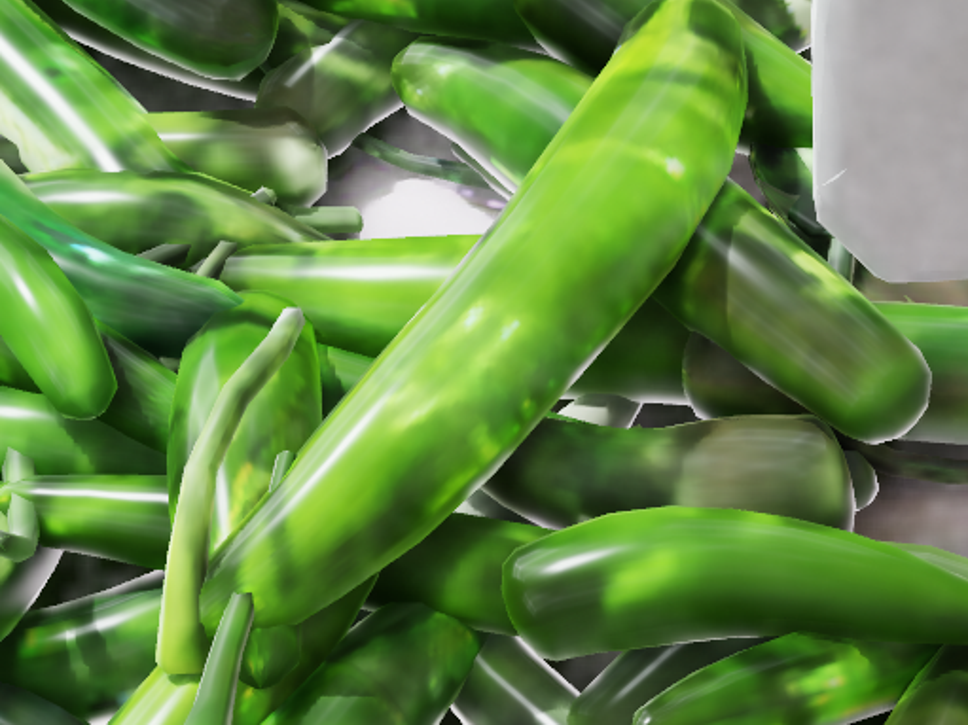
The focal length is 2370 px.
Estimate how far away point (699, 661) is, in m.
0.356
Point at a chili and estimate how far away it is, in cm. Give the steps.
Location: (868, 580)
Edge pixels: (502, 587), (948, 570)
Apparent span = sqrt((948 - 502)^2 + (587 - 570)^2) = 446 px
True span: about 6.6 cm
Depth = focal length * true span / apparent span = 2370 * 6.6 / 446 = 35.1 cm
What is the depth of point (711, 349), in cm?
39.1
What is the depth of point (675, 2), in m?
0.411
